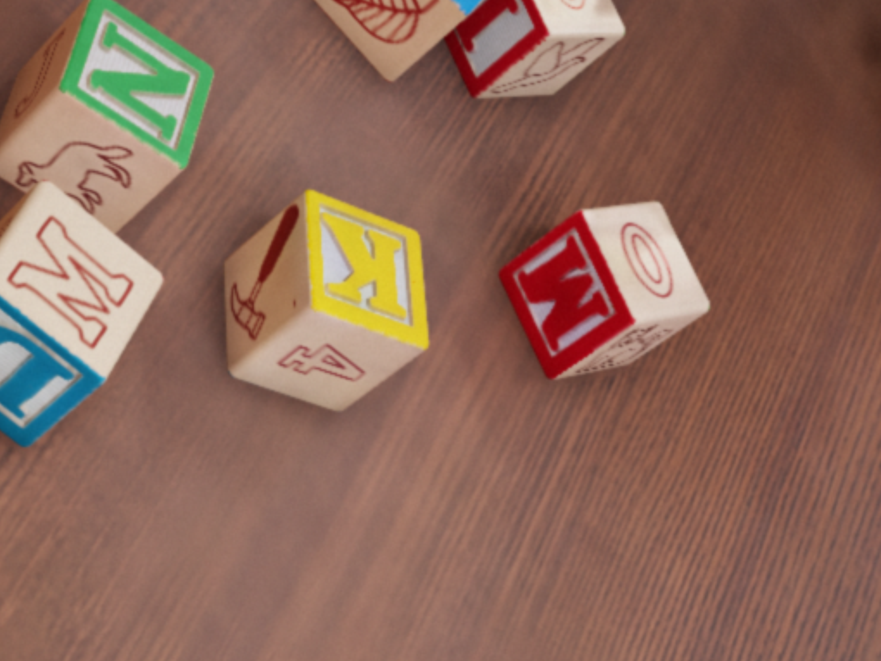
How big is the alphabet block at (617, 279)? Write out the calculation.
Real span ≈ 4.2 cm
Endpoints: (521, 326), (683, 248)
Span in pixels = √((683 - 521)² + (326 - 248)²) = 180 px
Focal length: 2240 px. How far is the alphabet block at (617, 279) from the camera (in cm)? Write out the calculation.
Depth = focal length · real span / span in pixels = 2240 · 4.2 / 180 = 52.3 cm
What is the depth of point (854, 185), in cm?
64.7
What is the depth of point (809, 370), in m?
0.594
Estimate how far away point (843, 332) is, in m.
0.612
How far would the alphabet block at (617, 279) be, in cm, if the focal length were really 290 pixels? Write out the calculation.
Depth = focal length · real span / span in pixels = 290 · 4.2 / 180 = 6.8 cm
